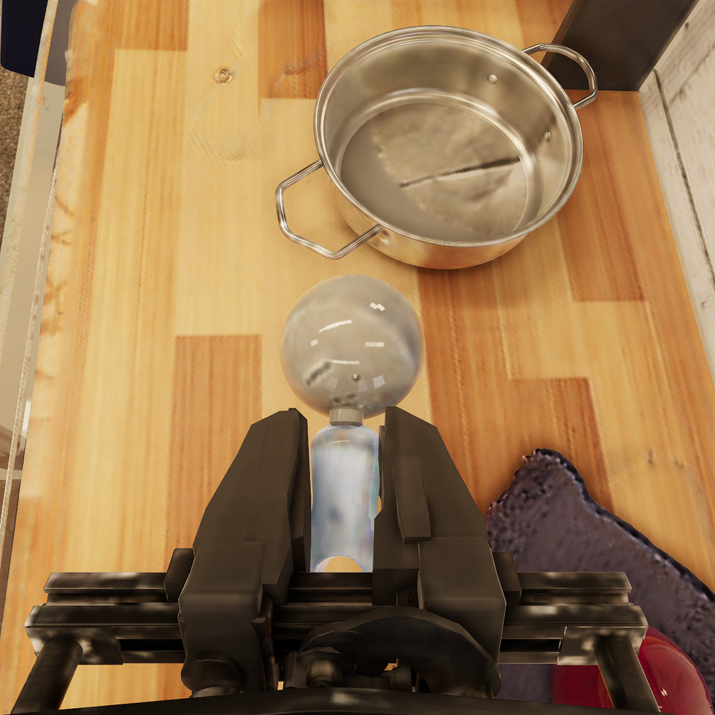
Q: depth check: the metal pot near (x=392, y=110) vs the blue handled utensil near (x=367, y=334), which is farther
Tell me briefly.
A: The metal pot, by depth.
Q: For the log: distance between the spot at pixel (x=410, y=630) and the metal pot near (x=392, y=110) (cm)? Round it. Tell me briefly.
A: About 23 cm apart.
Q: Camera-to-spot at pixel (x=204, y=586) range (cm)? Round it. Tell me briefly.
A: Approximately 10 cm.
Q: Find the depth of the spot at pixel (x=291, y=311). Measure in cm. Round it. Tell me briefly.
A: That's 15 cm.
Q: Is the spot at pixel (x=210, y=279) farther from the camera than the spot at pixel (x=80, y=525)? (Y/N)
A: Y.
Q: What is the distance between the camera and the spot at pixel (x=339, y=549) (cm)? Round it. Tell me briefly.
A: 13 cm or so.
